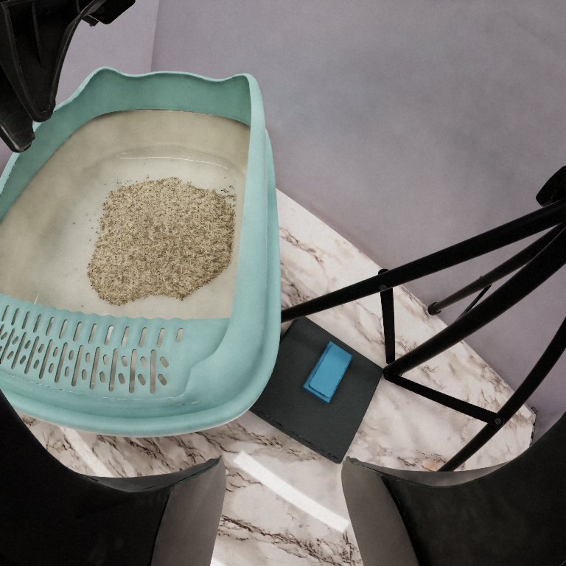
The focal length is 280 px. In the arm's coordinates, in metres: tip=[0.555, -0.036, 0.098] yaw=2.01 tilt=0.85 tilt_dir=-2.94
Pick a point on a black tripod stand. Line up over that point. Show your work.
Black tripod stand: at (536, 261)
Spot straight below the gripper: (240, 450)
Gap right in the image ≈ 0.164 m
Gap up in the image ≈ 0.090 m
Image right, in the arm's axes = (cos(yaw), sin(yaw)) = (cos(2.01), sin(2.01)) = (-0.425, 0.905)
Image up, in the arm's axes = (-sin(yaw), cos(yaw)) = (-0.905, -0.425)
Move = gap right * image right + gap up * image up = 0.164 * (-0.425, 0.905) + 0.090 * (-0.905, -0.425) = (-0.151, 0.110) m
New position = tip + move = (0.555, -0.036) + (-0.151, 0.110) = (0.404, 0.074) m
Length of the move = sqrt((-0.151)^2 + 0.110^2) = 0.187 m
Already lined up (within 0.02 m)? 0.187 >= 0.02, so no
